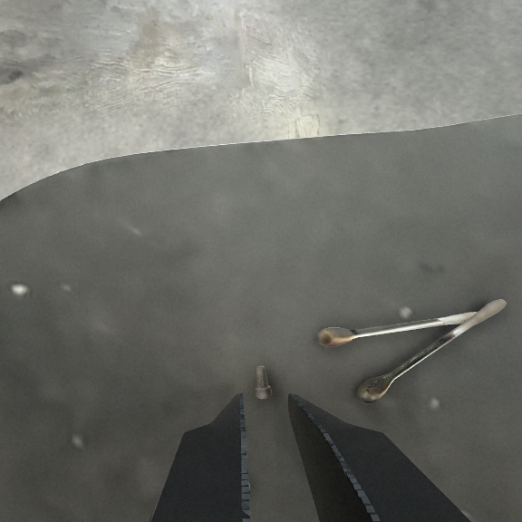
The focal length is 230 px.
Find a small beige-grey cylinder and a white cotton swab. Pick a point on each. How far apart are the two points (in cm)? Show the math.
Small beige-grey cylinder: pixel (263, 382), depth ≈ 9.3 cm
White cotton swab: pixel (333, 338), depth ≈ 9.3 cm
Gap in the image plane ≈ 3.4 cm
Depth gap = 9.3 - 9.3 = 0.0 cm
Straight-line distance = √(gap in the image plane² + depth gap²) = √(3.4² + 0.0²) = 3.4 cm
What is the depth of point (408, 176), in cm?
10.8
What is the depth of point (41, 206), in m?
0.106
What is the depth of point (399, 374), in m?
0.093
